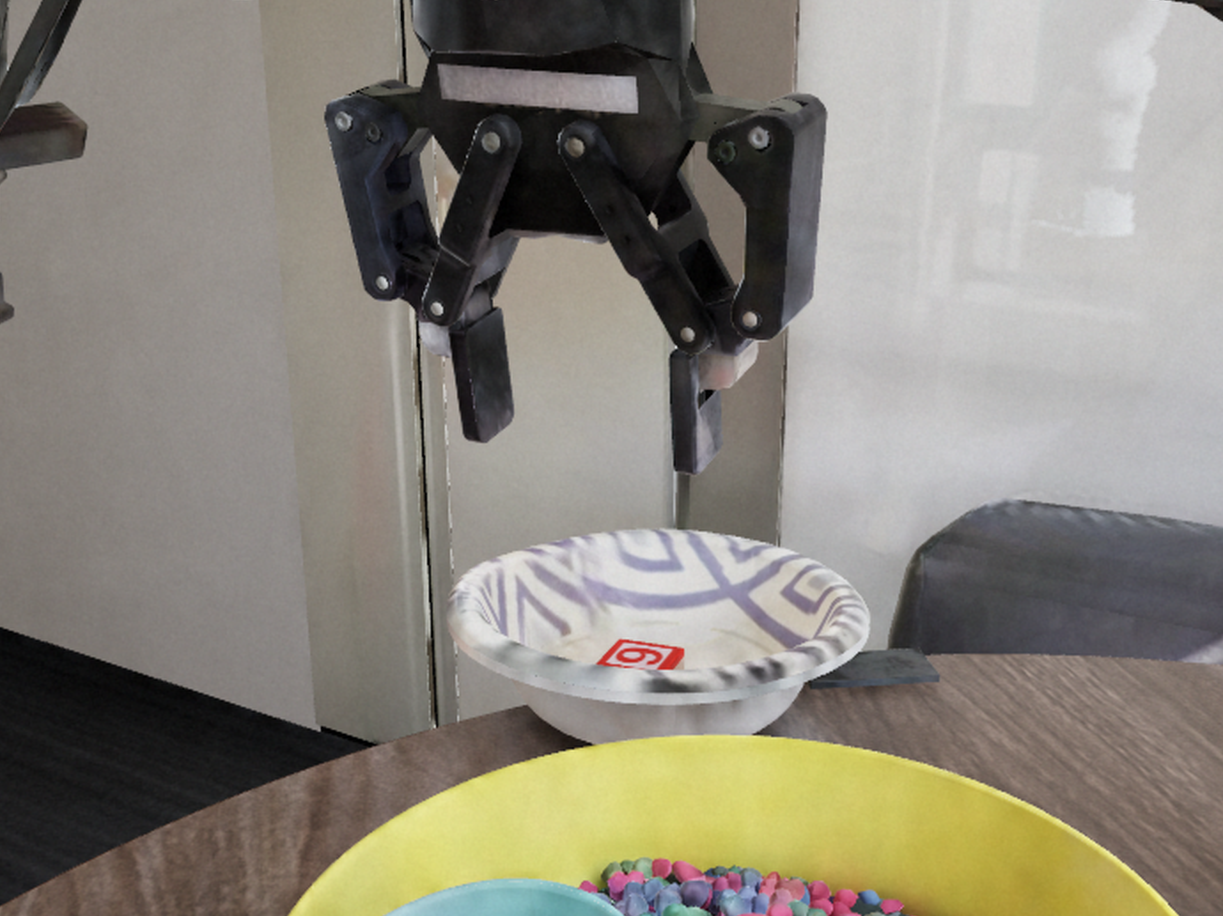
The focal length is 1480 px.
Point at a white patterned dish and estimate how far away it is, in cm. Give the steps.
Location: (793, 621)
Opposite edges: (459, 646), (869, 621)
Span in pixels = sqrt((869 - 459)**2 + (646 - 621)**2) = 411 px
Real span ~ 14.0 cm
Depth = focal length * real span / span in pixels = 1480 * 14.0 / 411 = 50.4 cm
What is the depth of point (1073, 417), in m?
1.812
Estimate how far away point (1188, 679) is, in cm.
55.9
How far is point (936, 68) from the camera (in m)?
1.779
